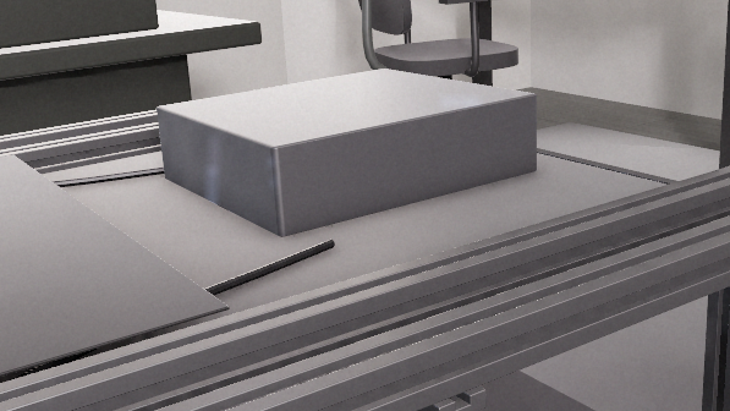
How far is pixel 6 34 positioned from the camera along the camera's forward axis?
1.844m

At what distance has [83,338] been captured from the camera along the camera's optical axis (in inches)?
18.59

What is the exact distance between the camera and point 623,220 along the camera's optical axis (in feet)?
2.016

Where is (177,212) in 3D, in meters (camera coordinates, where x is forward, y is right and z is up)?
(0.763, -0.155, -0.006)

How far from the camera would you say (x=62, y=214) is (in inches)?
26.94

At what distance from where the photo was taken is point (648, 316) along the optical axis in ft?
1.750

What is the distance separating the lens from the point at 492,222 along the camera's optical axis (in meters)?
0.695

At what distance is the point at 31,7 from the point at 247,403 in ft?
5.443

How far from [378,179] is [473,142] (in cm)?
9.7

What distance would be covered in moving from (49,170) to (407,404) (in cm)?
59.9

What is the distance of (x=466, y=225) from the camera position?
0.690 m

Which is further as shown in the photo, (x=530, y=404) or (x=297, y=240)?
(x=530, y=404)

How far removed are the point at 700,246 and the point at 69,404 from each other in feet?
1.203

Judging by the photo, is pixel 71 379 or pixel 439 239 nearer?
pixel 71 379

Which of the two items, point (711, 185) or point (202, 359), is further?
point (711, 185)

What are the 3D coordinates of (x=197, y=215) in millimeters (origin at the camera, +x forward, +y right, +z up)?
(750, -137, -8)

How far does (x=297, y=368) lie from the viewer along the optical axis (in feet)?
1.418
